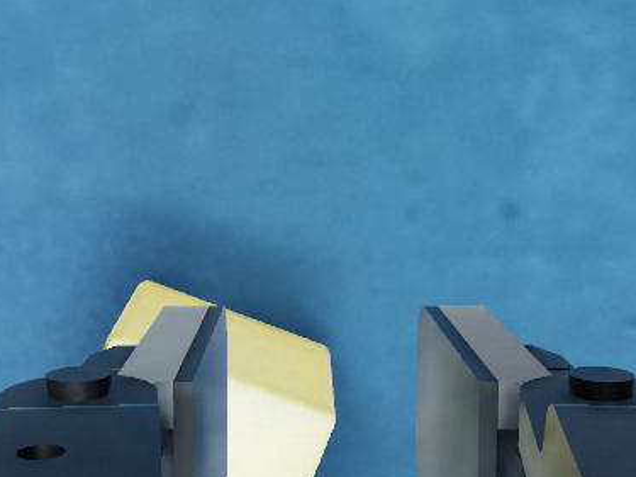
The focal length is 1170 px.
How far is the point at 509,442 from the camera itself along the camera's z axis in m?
0.09

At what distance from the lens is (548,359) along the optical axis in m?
0.12

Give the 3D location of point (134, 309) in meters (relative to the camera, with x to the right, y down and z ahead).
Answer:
(-0.057, 0.022, 0.365)

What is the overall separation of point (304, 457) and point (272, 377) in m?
0.03

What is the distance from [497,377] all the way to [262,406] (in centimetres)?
24.8

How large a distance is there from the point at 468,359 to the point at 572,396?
17mm

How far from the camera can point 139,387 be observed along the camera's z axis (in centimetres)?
9.0

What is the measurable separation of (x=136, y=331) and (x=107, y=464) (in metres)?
0.29

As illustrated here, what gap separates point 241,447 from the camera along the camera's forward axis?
344 mm

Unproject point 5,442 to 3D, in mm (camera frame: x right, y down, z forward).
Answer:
(-16, 11, 60)

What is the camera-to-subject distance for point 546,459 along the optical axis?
0.07 metres

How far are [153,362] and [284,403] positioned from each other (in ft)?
0.79

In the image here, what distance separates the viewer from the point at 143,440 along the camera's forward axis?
0.06m

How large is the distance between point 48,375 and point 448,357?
4.1 centimetres

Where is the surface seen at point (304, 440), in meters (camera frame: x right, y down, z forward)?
(-0.004, 0.059, 0.344)

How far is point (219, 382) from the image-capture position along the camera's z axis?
0.12 m

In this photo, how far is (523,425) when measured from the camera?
8.7cm

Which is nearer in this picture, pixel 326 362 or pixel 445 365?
pixel 445 365

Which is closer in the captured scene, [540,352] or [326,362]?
[540,352]

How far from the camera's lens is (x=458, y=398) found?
107 mm
